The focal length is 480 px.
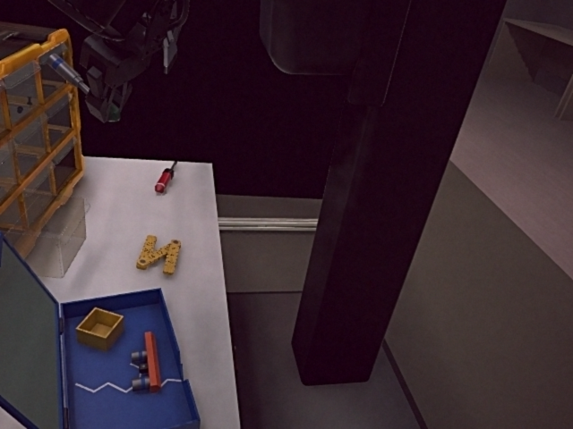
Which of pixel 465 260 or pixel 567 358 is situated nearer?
pixel 567 358

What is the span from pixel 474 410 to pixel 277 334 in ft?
2.205

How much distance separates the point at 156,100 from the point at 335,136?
812 millimetres

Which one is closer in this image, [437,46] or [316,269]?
[437,46]

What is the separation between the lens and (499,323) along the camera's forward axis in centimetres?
180.8

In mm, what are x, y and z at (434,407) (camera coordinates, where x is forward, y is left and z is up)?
(1432, -446, -581)

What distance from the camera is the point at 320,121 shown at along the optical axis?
217.9cm

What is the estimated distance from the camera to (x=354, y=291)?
1010mm

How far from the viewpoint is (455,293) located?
1923 mm

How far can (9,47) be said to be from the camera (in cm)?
75.6

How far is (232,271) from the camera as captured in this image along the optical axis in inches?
72.15

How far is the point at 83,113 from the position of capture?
6.360 ft

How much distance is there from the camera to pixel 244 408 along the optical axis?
1079 mm

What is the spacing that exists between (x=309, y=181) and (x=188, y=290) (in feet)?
5.207

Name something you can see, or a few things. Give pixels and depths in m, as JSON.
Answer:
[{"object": "bin", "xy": [111, 324], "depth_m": 0.700}, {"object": "bar", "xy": [144, 383], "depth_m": 0.617}, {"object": "ruler", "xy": [162, 252], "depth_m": 0.863}]

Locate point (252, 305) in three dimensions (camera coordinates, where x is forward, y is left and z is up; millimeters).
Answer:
(1368, 96, -261)

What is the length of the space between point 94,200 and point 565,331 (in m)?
1.757

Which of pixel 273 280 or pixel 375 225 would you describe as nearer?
pixel 375 225
